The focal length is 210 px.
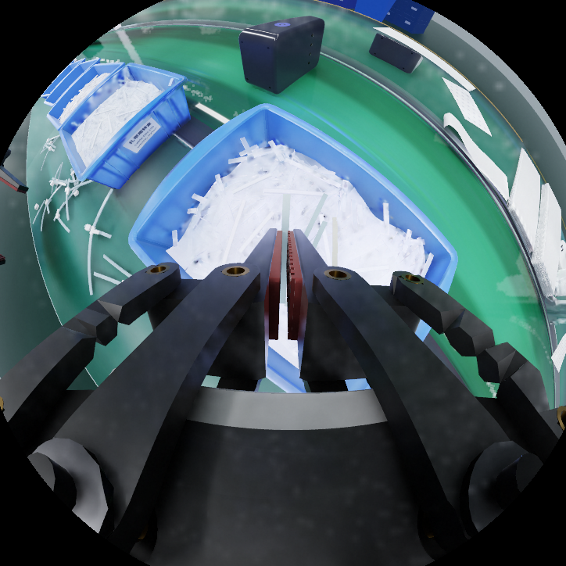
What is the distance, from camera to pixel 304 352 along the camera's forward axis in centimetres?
4.9

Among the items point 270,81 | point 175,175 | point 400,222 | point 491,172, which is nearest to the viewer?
point 175,175

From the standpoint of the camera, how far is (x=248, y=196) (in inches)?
7.22

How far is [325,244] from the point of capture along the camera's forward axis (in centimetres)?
17.7

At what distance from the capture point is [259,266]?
0.062 metres

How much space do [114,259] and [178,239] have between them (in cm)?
12.0

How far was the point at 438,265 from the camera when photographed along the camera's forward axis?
0.531 ft

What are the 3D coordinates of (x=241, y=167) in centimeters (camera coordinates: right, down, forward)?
(-4.2, -11.5, 19.0)

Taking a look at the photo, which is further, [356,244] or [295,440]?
[356,244]

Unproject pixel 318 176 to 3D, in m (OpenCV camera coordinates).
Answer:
(0.030, -0.090, 0.165)

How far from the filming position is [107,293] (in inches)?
1.31

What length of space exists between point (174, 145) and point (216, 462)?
0.342 meters

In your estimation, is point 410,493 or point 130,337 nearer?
point 410,493

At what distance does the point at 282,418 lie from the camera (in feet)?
0.065

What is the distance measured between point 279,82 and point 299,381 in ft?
1.227

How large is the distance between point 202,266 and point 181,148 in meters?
0.196

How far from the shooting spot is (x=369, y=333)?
2.7cm
